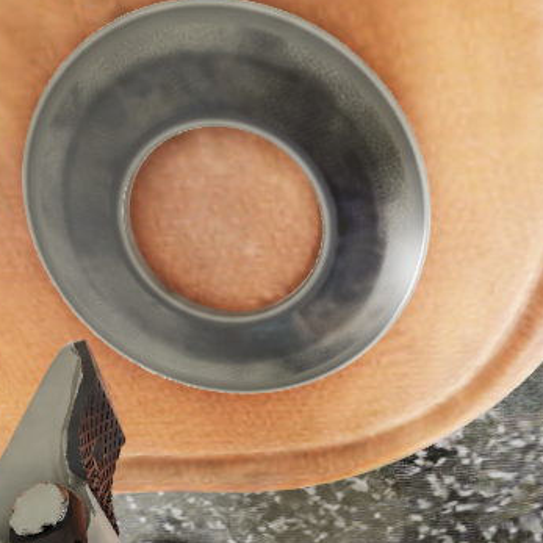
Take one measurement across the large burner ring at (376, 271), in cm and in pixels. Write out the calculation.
Real span: about 13.4 cm
Opposite edges: (23, 194), (429, 194)
Apparent span = 429 - 23 = 406 px
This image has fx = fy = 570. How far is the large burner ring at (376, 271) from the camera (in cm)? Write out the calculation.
Depth = focal length * real span / apparent span = 570 * 13.4 / 406 = 18.8 cm
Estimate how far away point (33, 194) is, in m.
0.189
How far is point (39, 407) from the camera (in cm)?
10.5
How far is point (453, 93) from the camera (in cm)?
17.1
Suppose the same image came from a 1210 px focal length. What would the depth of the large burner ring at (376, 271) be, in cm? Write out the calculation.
Depth = focal length * real span / apparent span = 1210 * 13.4 / 406 = 39.9 cm
